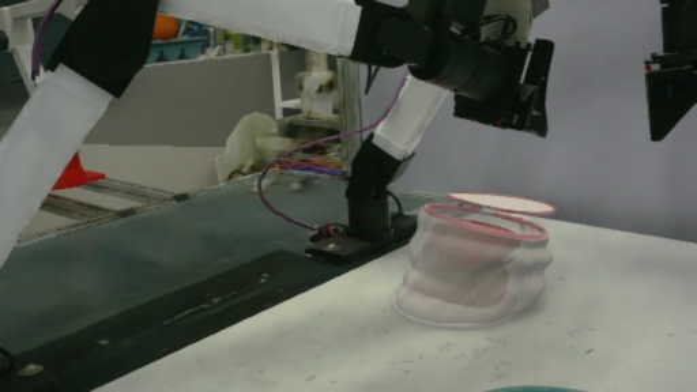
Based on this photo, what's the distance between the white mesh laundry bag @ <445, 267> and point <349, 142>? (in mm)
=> 672 millimeters
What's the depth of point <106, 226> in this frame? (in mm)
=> 1244 millimeters
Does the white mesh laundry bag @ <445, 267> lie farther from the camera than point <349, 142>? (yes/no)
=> no
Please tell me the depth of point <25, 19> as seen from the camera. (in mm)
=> 1568 millimeters
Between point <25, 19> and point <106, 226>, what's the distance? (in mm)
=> 611 millimeters
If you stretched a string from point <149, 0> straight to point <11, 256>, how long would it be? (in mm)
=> 679 millimeters
